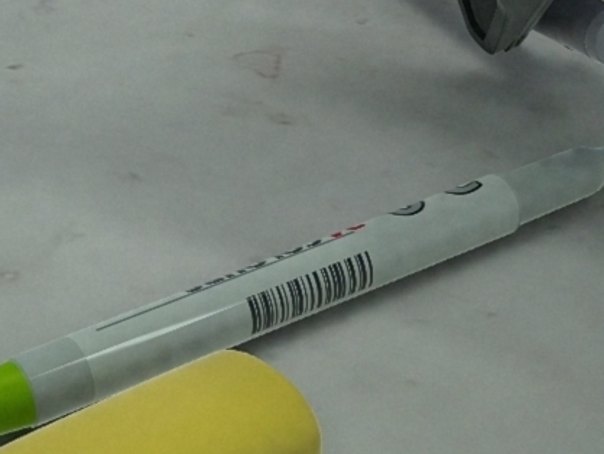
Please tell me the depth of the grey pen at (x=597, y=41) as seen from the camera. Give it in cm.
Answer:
The camera is 30.3 cm from the grey pen at (x=597, y=41).
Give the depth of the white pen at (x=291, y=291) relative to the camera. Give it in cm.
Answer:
Roughly 25.3 cm.
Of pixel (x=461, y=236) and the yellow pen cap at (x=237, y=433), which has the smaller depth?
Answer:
the yellow pen cap at (x=237, y=433)
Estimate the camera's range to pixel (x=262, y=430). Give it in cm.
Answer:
The depth is 21.1 cm.
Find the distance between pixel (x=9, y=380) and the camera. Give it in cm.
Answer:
Approximately 23.1 cm.
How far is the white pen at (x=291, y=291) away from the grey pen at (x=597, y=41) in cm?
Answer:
They're about 8.6 cm apart.
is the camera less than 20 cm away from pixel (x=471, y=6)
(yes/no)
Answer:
no
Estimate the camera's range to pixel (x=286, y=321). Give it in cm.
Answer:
The depth is 25.5 cm.
